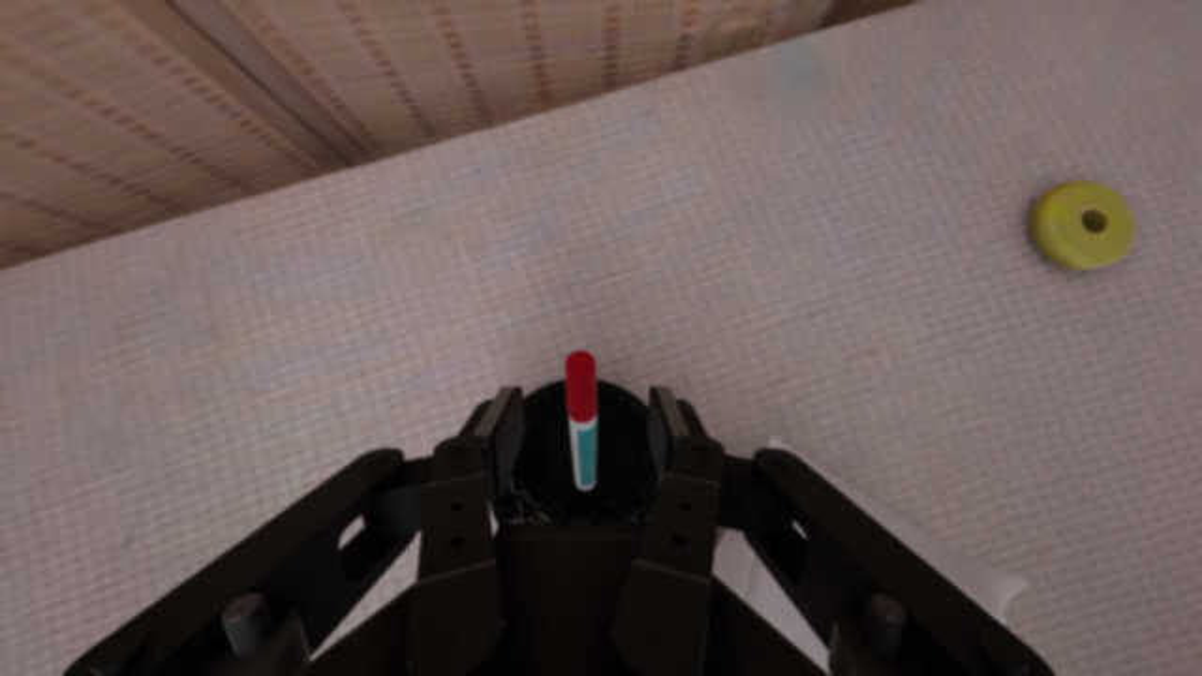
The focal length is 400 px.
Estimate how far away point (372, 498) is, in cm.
9.1
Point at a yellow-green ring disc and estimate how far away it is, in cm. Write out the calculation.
Location: (1073, 224)
Endpoints: (1082, 180), (1082, 269)
Size in pixels = 269 - 180 = 89 px
Actual size ≈ 6.7 cm
Depth = focal length · actual size / size in pixels = 400 · 6.7 / 89 = 30.1 cm
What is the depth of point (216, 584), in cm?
6.7
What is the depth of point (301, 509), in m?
0.084
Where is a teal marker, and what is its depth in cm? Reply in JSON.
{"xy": [583, 459], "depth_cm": 22.8}
